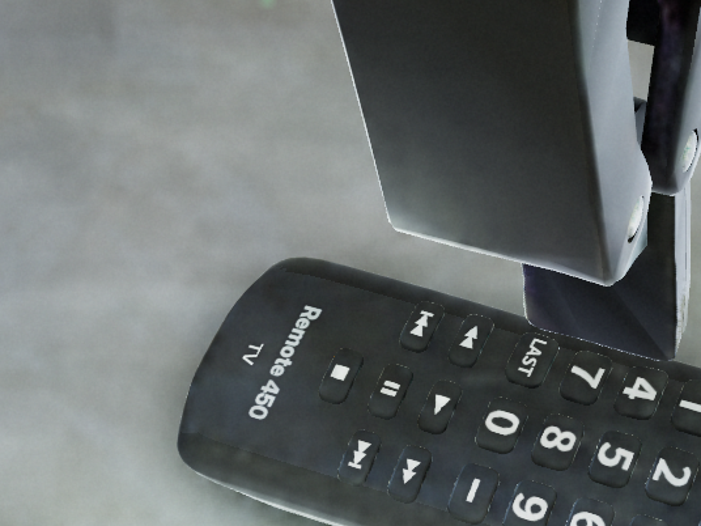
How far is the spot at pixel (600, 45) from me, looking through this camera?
The spot at pixel (600, 45) sits about 20.3 cm away.
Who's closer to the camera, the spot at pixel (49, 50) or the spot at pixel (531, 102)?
That would be the spot at pixel (531, 102).
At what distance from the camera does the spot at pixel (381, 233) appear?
Close to 43.9 cm.
